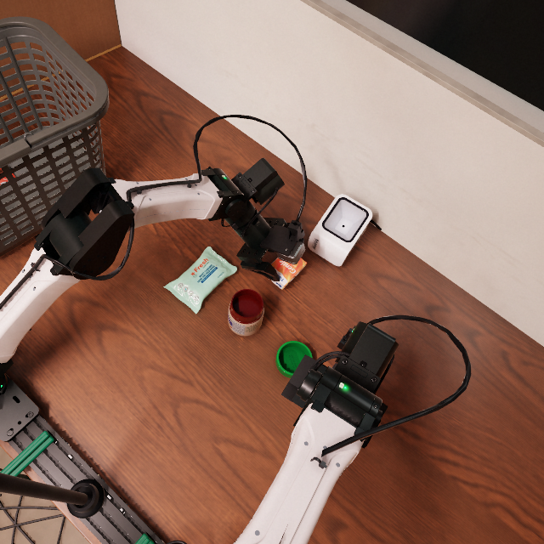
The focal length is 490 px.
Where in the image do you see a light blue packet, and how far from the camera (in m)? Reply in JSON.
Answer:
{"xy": [212, 275], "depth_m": 0.973}

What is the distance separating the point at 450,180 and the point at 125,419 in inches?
28.35

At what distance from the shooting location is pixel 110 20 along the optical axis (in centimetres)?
123.0

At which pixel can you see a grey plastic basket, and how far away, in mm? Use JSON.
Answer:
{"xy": [38, 183], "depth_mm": 866}

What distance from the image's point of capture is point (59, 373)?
0.874m

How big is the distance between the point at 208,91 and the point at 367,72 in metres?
0.469

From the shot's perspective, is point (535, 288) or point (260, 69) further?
point (260, 69)

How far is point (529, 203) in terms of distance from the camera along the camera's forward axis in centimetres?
81.7

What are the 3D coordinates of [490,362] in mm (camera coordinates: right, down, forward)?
(436, 181, 975)

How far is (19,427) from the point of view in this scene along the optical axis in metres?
0.798

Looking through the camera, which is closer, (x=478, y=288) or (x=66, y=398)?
(x=66, y=398)

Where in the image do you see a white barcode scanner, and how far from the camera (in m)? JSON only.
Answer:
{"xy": [336, 240], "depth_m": 1.000}

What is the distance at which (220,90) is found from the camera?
3.794 feet

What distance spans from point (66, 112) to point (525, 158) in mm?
882

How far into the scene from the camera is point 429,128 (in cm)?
85.0

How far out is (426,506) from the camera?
0.833m

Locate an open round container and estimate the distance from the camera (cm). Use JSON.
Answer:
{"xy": [246, 321], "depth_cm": 88.8}

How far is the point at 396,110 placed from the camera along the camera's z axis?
34.30 inches

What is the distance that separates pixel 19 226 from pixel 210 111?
1.740 ft

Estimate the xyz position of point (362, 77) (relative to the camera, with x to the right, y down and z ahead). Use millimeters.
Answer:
(162, -348, 873)

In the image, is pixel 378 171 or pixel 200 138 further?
pixel 200 138
